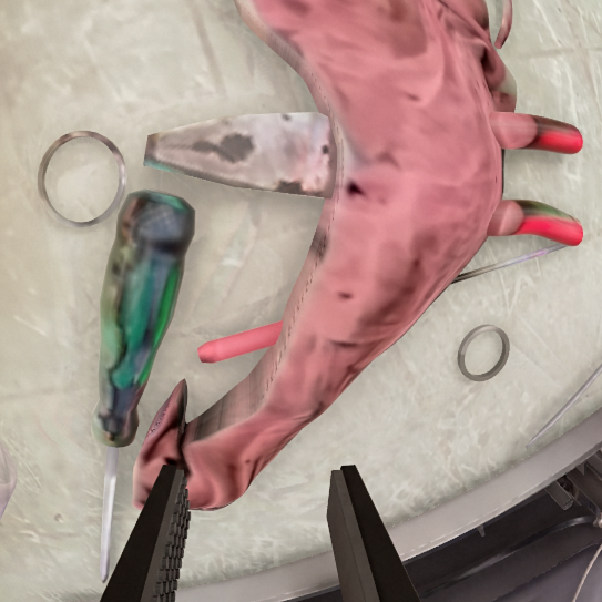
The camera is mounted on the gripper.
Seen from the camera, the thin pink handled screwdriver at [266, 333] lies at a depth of one hundred eighty millimetres.
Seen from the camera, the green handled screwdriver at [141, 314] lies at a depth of one hundred fifty-two millimetres.
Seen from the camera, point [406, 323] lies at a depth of one hundred sixty-nine millimetres.
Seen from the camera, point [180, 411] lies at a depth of one hundred seventy-four millimetres.
